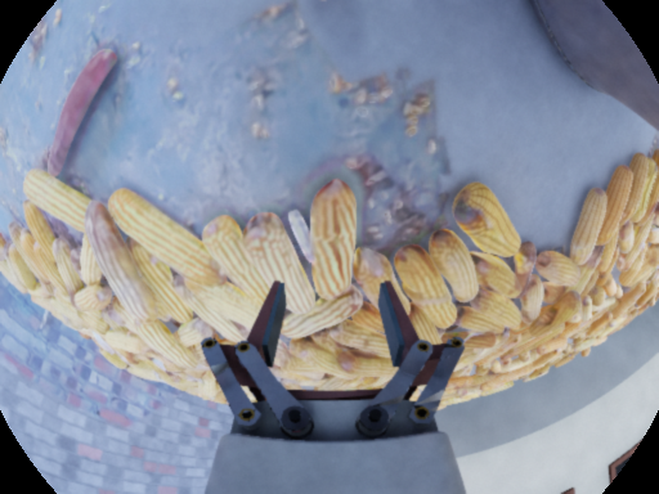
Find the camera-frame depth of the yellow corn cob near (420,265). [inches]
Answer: 11.1 in.
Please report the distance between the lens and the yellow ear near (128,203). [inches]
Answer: 8.6 in.
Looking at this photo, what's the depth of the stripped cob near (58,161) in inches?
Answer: 6.5 in.
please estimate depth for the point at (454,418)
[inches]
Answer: 53.3 in.
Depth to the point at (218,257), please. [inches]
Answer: 10.3 in.
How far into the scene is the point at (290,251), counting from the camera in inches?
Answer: 10.7 in.
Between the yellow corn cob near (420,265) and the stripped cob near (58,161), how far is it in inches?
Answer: 18.4 in.
